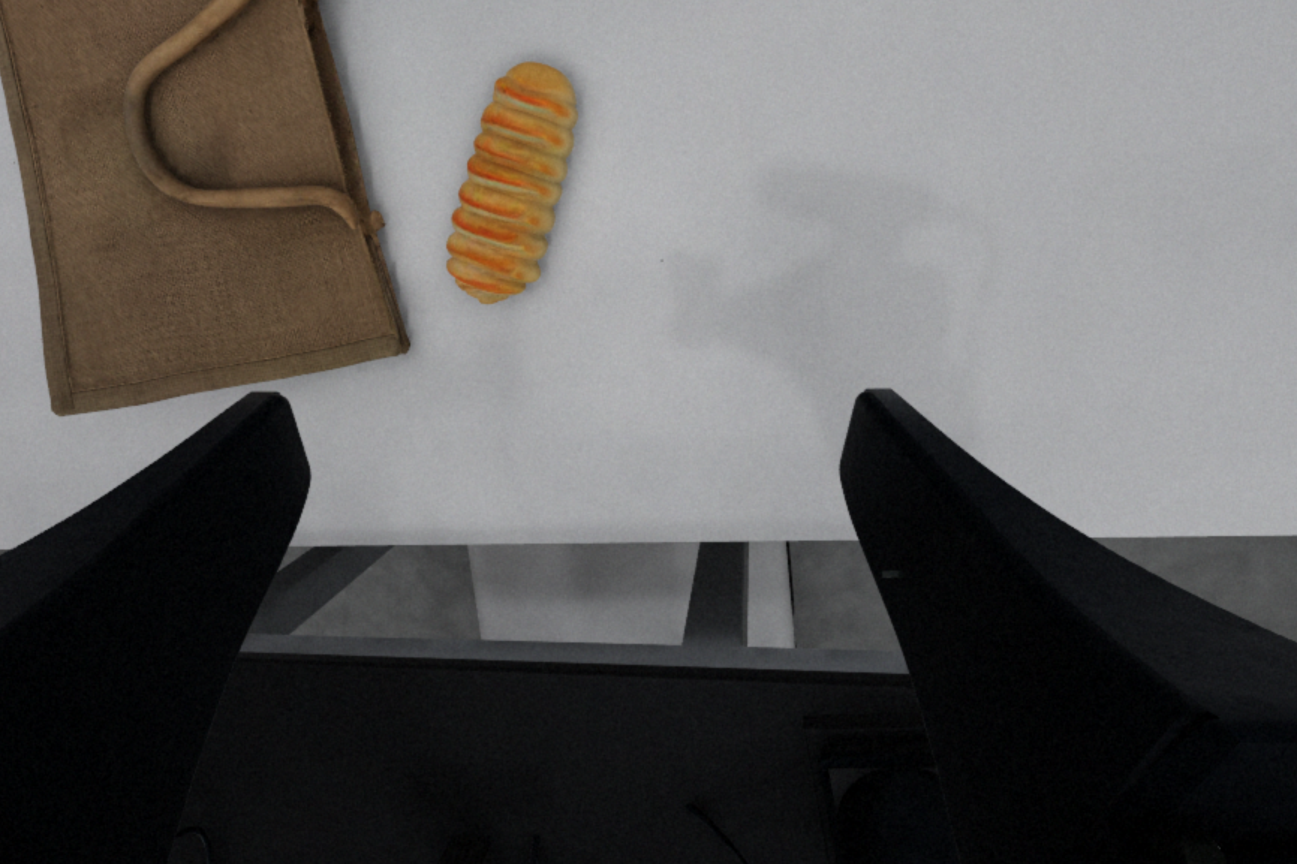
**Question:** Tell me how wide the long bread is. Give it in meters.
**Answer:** Probably around 0.065 m.

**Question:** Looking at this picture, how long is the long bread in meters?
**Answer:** Looks like 0.163 m.

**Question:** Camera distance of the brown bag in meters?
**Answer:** Estimated at 0.452 m.

